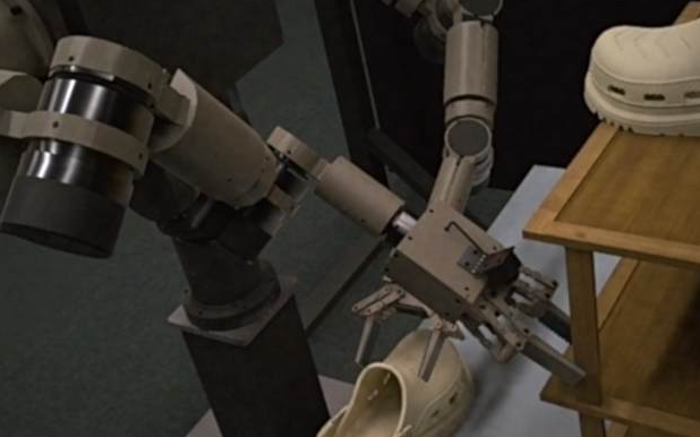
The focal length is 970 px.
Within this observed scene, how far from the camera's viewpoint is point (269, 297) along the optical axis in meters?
1.284

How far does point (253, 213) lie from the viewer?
87.1 centimetres

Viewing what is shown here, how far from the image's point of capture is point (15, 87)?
671mm

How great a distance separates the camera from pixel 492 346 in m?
0.859

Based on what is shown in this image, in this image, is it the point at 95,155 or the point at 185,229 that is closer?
the point at 95,155

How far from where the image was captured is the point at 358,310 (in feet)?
3.819

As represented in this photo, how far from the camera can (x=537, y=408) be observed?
1.158 m

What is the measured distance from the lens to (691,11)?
1093mm

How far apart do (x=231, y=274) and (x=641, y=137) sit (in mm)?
565

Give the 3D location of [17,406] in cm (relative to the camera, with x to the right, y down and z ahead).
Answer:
(-81.0, 45.9, 234.4)

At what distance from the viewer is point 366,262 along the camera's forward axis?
8.269 ft

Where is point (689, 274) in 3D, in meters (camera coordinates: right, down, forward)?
(0.350, 0.058, 1.012)

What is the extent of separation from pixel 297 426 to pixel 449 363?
0.329 metres

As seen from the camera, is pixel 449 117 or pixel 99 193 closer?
pixel 99 193

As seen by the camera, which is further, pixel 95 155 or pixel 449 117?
pixel 449 117

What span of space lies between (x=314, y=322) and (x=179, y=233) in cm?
118.4
